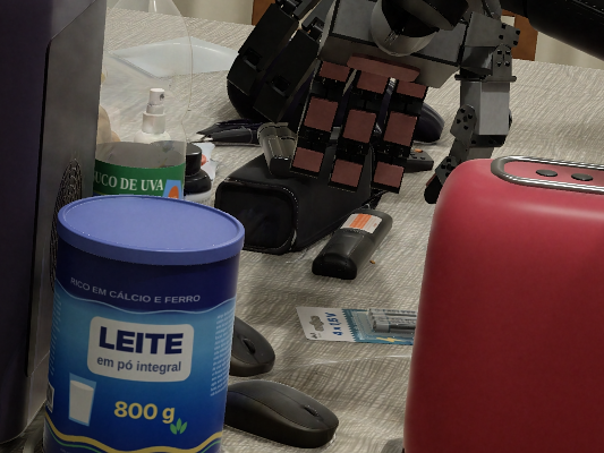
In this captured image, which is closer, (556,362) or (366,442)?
(556,362)

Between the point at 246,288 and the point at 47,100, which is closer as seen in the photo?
the point at 47,100

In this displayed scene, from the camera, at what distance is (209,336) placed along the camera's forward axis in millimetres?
1834

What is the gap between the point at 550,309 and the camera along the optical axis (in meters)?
1.79

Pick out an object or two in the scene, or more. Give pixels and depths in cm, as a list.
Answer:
- black mouse (251, 406): 195.1 cm

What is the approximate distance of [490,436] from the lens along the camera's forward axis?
71.51 inches

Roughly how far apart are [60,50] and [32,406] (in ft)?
0.88

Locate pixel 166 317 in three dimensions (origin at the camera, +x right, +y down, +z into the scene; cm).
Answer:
(-9.5, 6.3, 181.0)

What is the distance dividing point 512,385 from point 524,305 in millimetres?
59

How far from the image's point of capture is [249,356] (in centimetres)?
208.1

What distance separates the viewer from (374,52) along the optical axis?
2.08 m

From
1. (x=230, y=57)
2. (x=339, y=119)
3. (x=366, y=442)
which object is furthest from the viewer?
(x=230, y=57)

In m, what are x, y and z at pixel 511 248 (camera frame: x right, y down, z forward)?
(0.144, 0.015, 1.783)

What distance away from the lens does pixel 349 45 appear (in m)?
2.08

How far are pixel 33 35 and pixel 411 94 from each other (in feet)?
1.72

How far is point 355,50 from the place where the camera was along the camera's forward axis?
209.1 cm

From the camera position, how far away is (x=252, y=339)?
6.878ft

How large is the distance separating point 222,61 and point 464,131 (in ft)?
3.45
